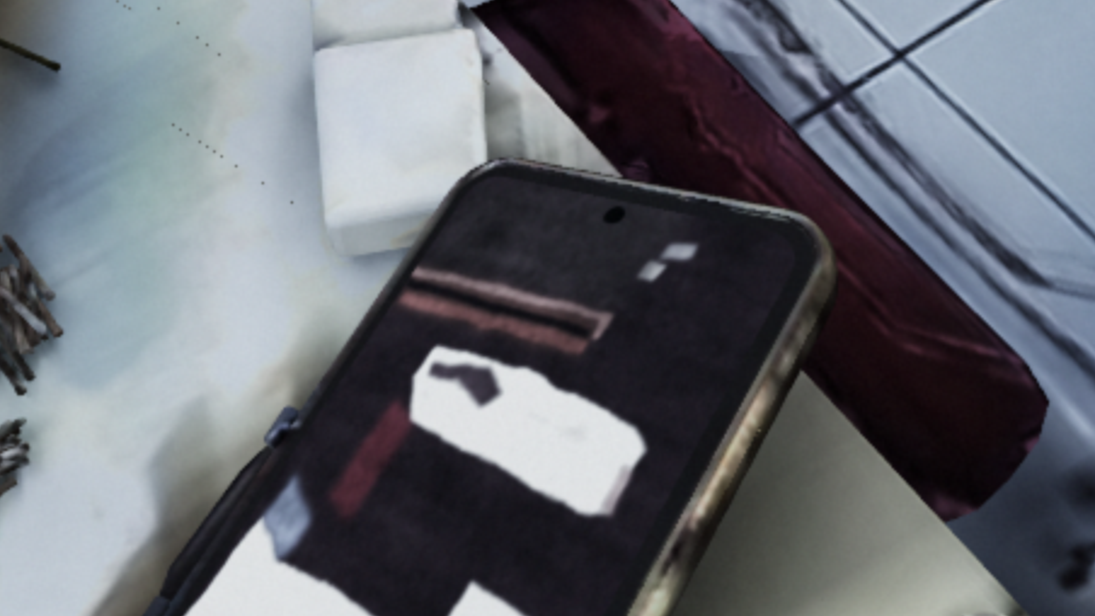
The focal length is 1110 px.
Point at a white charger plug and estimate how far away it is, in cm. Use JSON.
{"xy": [393, 42], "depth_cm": 24.0}
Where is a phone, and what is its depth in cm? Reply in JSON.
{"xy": [413, 561], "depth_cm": 16.7}
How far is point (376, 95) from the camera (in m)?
0.234
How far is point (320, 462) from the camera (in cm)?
19.0
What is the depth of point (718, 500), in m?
0.149
